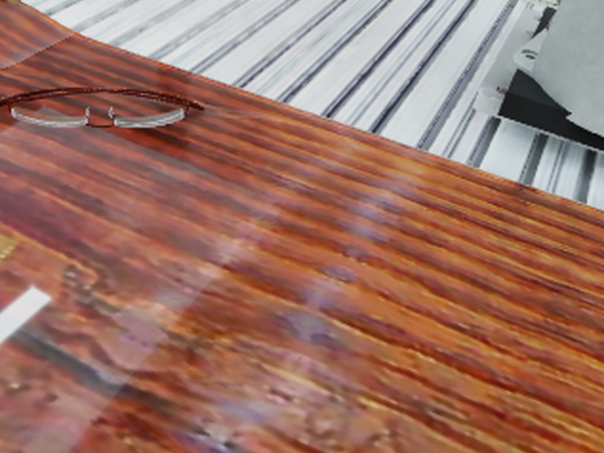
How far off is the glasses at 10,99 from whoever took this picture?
Around 441 millimeters
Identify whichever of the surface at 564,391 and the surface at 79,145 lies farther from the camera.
The surface at 79,145
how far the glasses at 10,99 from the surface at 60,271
Around 155 millimeters
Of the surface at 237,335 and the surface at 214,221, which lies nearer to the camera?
The surface at 237,335
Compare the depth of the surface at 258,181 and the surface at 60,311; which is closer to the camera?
The surface at 60,311
